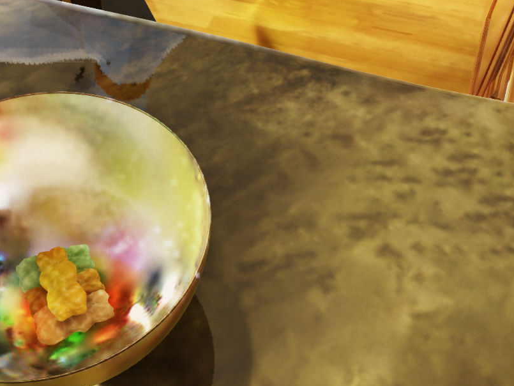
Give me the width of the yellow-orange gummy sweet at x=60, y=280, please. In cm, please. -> About 1.3 cm
